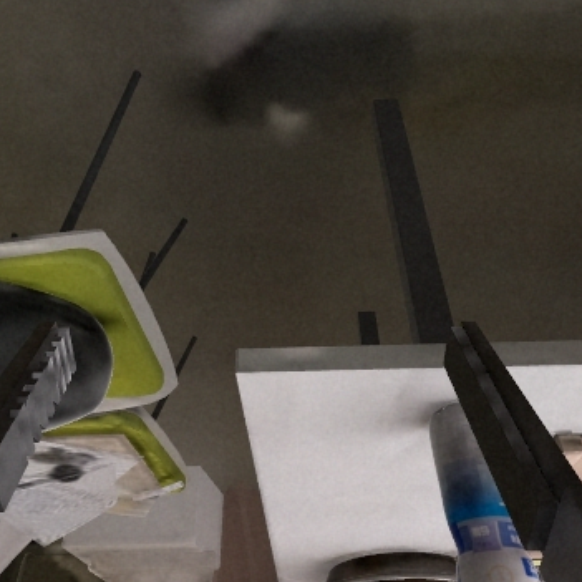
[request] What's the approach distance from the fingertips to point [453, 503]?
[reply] 23 cm.
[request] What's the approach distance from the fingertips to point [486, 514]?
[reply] 22 cm.
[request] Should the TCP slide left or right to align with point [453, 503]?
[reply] Right.
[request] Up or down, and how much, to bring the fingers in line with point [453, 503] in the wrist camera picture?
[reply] Down by 32 cm.
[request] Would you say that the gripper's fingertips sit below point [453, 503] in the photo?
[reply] No.
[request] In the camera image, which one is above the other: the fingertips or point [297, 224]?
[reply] Point [297, 224].
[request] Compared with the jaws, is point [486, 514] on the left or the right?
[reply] Right.
